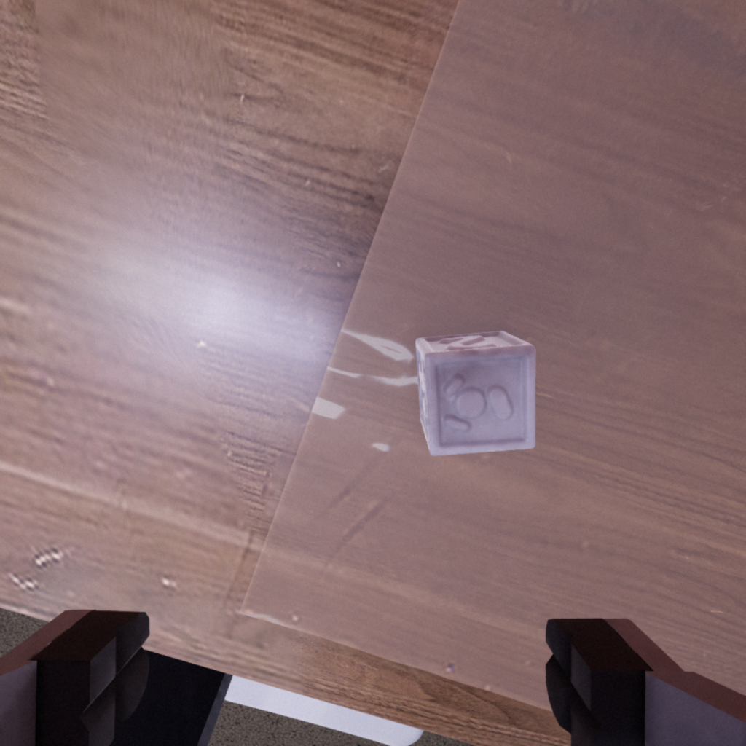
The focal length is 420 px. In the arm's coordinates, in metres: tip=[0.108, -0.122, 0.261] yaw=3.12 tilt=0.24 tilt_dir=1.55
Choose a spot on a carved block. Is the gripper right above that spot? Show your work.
Carved block: pixel (481, 375)
Where the gripper would land: (368, 395)
Gap right in the image ≈ 0.054 m
Gap up in the image ≈ 0.025 m
Image right, in the arm's axes = (cos(yaw), sin(yaw)) = (cos(3.12), sin(3.12)) = (-1.000, 0.022)
Image up, in the arm's axes = (-sin(yaw), cos(yaw)) = (-0.022, -1.000)
Move = gap right × image right + gap up × image up = 0.054 × (-1.000, 0.022) + 0.025 × (-0.022, -1.000) = (-0.055, -0.024) m
Target = tip + move = (0.108, -0.122) + (-0.055, -0.024) = (0.053, -0.146) m
Distance to move = √((-0.055)² + (-0.024)²) = 0.060 m
Lined up (within 0.02 m)? 0.060 ≥ 0.02, so no
